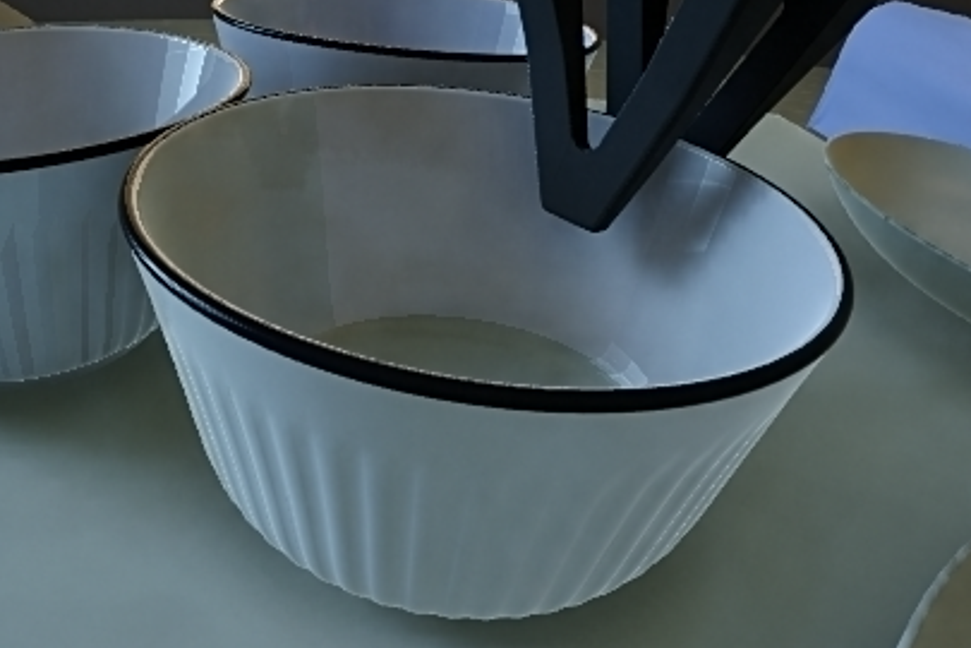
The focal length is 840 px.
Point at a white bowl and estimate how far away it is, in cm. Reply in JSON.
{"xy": [480, 392], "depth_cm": 7.9}
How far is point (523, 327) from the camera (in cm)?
18.5
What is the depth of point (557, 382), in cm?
17.5
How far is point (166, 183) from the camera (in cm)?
12.8
